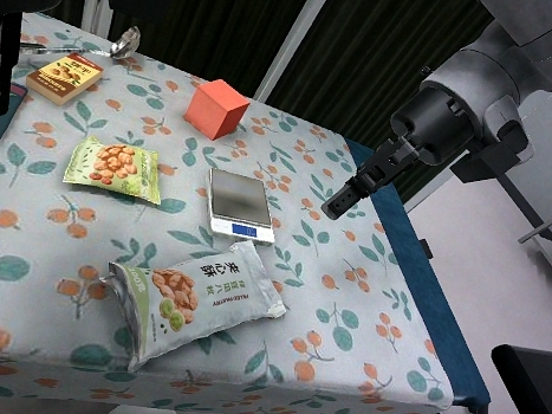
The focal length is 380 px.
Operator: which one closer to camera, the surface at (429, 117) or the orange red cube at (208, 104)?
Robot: The surface at (429, 117)
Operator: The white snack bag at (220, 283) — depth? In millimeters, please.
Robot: Approx. 439 millimetres
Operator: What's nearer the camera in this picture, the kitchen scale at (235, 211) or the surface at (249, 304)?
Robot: The surface at (249, 304)
